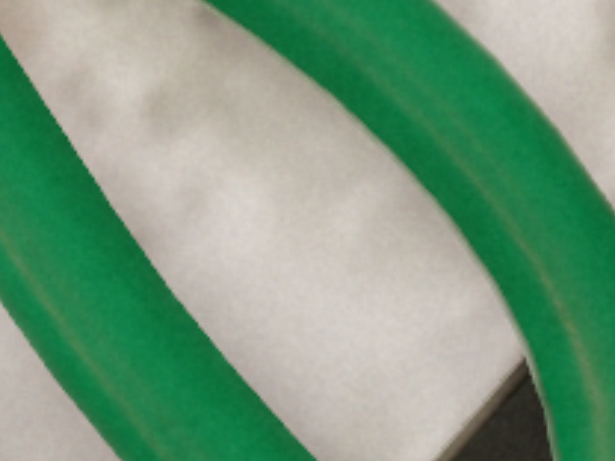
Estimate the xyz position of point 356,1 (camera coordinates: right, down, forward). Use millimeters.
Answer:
(4, -18, 139)

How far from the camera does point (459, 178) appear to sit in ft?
0.460

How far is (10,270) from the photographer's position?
0.441ft

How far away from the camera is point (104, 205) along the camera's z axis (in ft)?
0.452

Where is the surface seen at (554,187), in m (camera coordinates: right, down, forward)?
(0.020, -0.003, 0.140)

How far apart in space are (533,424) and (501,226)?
649mm

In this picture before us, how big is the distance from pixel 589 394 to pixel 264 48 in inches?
1.51

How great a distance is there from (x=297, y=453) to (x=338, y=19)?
0.034 m

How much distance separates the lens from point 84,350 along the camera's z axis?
13.4 cm

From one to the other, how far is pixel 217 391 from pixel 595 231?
33 millimetres

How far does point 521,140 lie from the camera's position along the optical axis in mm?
140

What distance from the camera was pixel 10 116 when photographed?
13.5 cm

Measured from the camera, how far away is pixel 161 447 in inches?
5.31

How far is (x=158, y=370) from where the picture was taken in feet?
0.442

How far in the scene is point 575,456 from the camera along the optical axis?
0.465ft

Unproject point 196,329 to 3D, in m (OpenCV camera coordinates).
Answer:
(-0.009, 0.008, 0.138)
